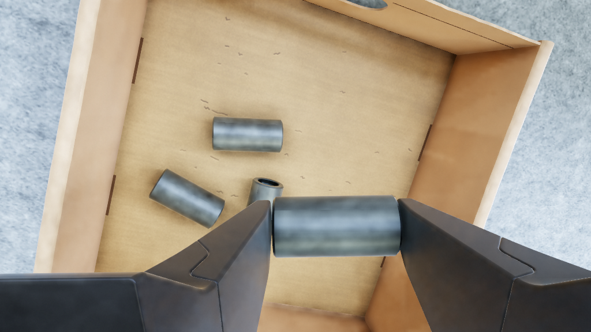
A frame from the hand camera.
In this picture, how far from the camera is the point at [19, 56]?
Somewhere near 0.176 meters.
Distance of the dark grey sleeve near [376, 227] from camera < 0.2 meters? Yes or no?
yes
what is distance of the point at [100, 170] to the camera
Maybe 0.168 meters.
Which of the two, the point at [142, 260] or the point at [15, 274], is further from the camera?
The point at [142, 260] is more distant.
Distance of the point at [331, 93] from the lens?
Somewhere near 0.203 meters.
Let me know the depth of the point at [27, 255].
Around 0.198 meters.
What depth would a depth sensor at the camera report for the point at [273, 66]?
Close to 0.194 meters.
